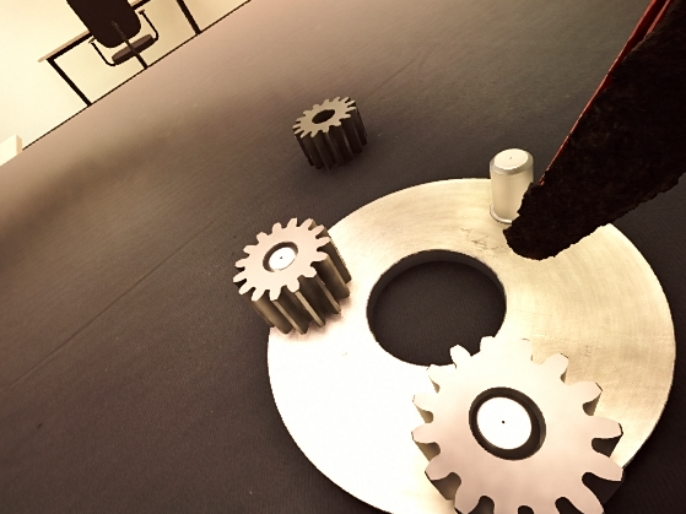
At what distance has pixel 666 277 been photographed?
12.5 cm

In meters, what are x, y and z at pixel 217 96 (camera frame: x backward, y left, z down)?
(-0.411, 0.140, -0.179)

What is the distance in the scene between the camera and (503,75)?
0.235 meters

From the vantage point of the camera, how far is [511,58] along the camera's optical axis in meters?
0.244

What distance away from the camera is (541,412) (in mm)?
82

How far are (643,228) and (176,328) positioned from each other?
0.209m

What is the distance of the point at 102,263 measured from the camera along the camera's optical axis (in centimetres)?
26.4

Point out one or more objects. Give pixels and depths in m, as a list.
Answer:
- metallic planetary gear (338,139): 0.227 m

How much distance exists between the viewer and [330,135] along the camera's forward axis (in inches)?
8.63

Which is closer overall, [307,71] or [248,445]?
[248,445]

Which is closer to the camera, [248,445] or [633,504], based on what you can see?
[633,504]

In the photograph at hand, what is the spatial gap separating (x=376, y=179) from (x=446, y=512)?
0.159m

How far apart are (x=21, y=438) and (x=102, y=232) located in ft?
0.535

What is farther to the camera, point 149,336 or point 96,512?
point 149,336

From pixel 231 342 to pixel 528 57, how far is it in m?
0.246

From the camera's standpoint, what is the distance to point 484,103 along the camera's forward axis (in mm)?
223

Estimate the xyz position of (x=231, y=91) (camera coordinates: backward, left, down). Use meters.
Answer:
(-0.405, 0.123, -0.181)

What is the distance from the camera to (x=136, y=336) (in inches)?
7.84
